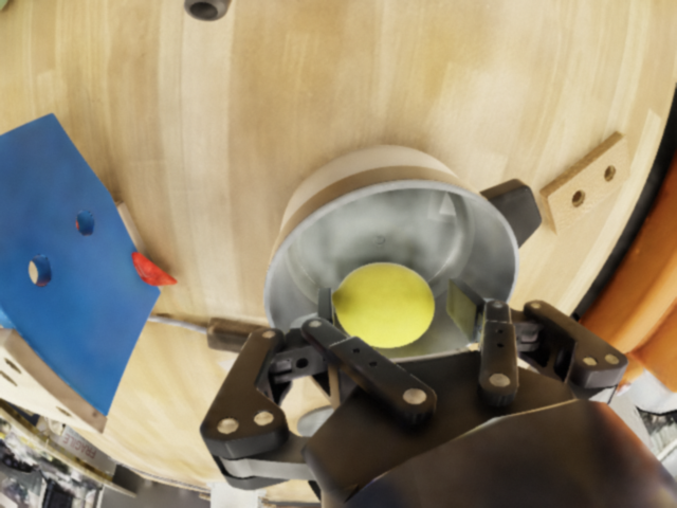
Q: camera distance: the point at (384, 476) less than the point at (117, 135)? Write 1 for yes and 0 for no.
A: 1
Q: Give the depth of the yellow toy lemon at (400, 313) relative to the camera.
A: 15.4 cm.
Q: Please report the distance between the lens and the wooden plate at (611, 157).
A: 14.2 cm.
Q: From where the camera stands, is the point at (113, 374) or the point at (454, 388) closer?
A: The point at (454, 388).
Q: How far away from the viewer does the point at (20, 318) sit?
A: 7.1 cm.
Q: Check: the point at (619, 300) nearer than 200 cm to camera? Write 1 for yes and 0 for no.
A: 1
